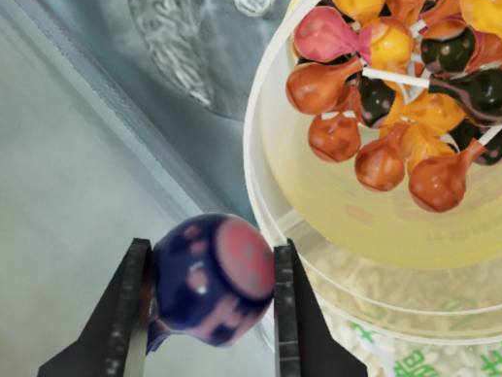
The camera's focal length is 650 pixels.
- Range to the orange-red lollipop near (444, 184)? Roughly is fine. Don't use digits.
- twenty-eight centimetres
- By how much should the gripper move forward to bring its tips level with the dark lollipop near (476, 90)? Roughly is fine. Don't use digits.
- thirteen centimetres
- Relative to the hand, does the orange-red lollipop near (444, 184) fall on the left or right?
- right
